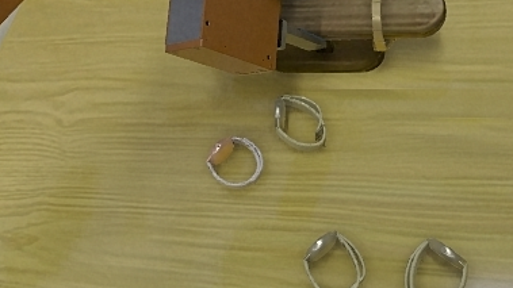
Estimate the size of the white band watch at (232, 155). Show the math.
Actual span ≈ 5.4 cm
Opposite edges: (223, 137), (247, 186)
Span in the image = √((247 - 223)² + (186 - 137)²) = 55 px
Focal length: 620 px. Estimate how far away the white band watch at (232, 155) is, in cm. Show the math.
Depth = focal length × actual span / span in the image = 620 × 5.4 / 55 = 60.9 cm
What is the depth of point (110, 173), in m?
0.656
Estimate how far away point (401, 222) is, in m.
0.555
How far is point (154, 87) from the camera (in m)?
0.705
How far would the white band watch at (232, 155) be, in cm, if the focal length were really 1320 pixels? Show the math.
Depth = focal length × actual span / span in the image = 1320 × 5.4 / 55 = 129.6 cm
